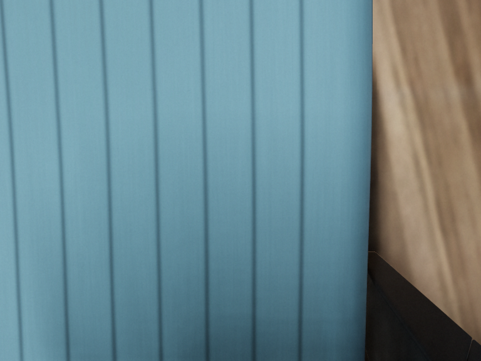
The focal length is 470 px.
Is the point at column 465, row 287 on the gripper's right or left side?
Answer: My answer: right.
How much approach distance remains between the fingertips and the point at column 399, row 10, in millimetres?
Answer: The point at column 399, row 10: 37 mm.
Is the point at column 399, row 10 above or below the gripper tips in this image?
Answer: The point at column 399, row 10 appears above the gripper tips in the image.
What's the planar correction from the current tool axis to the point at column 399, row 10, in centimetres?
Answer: It's 5.5 cm to the right and 5.5 cm up in the gripper's frame.
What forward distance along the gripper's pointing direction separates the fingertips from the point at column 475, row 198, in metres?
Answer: Still 0.016 m.
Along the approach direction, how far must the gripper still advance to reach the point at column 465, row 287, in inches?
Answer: 0.2 in or so.
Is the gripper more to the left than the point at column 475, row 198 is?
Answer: Yes.
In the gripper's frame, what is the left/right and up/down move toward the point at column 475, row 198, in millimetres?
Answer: Aligning the claw with the point at column 475, row 198 in the gripper frame takes 77 mm to the right and 10 mm up.
